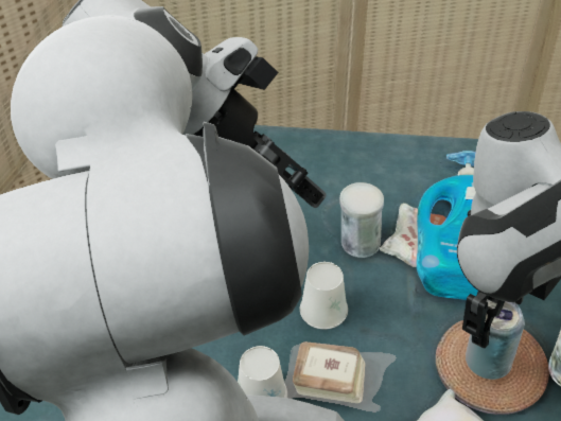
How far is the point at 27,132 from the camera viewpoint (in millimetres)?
489

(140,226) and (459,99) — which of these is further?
(459,99)

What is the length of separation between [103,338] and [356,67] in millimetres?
1690

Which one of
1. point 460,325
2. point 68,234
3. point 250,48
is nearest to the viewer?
point 68,234

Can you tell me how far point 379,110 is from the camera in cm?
217.7

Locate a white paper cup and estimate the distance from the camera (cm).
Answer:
(327, 308), 123.9 cm

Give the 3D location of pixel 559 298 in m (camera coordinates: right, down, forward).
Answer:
(0.425, 0.134, 1.298)

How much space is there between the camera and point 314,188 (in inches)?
38.10

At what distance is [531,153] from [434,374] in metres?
0.43

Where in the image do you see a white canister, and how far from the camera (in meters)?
(366,240), 1.335 meters

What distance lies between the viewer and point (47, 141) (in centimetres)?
48.6

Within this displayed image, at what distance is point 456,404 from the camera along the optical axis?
1.15 metres

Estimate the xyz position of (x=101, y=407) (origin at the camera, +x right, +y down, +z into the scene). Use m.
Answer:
(-0.098, 0.108, 0.475)

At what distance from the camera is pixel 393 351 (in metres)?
1.24

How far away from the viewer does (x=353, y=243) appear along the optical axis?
52.84 inches

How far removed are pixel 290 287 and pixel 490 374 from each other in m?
0.80

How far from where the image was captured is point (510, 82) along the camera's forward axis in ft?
7.09

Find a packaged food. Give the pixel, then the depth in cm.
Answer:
[337, 374], 117.4 cm

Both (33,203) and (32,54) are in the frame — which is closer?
(33,203)

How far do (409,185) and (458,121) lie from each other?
2.734 feet
